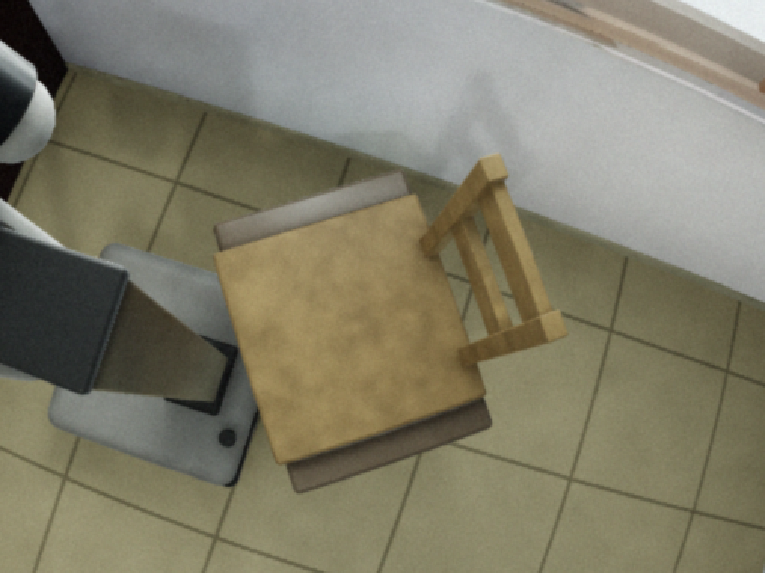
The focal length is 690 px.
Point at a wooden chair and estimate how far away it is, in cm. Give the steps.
Pixel: (406, 373)
Edges: (353, 182), (437, 447)
Size in pixels = √((437 − 353)² + (447 − 182)²) = 278 px
Real size ≈ 51.9 cm
Depth = focal length × real size / size in pixels = 690 × 51.9 / 278 = 128.8 cm
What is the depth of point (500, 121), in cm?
140.0
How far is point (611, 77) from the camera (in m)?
1.097
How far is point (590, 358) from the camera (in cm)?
175.4
